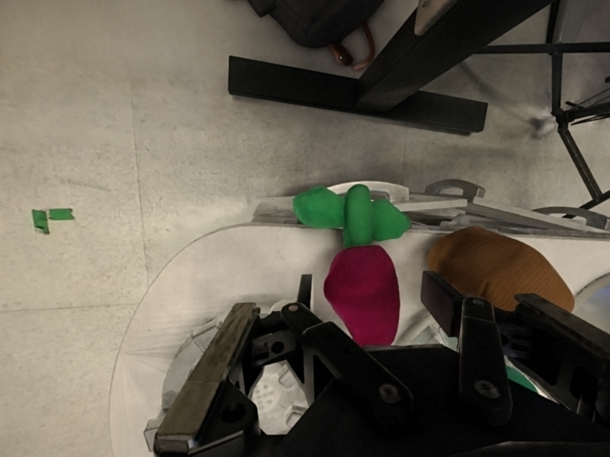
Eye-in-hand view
pixel (x=177, y=294) sideways correction: Left by 13 cm.
pixel (x=306, y=246) forward offset from the jaw tips along the tool axis: 3 cm.
forward distance from fingertips along the tool axis to pixel (x=177, y=294): 1 cm.
shift to point the gripper at pixel (x=577, y=287): Right by 22 cm; down by 4 cm.
pixel (x=577, y=287) approach depth from the gripper tips: 7 cm.
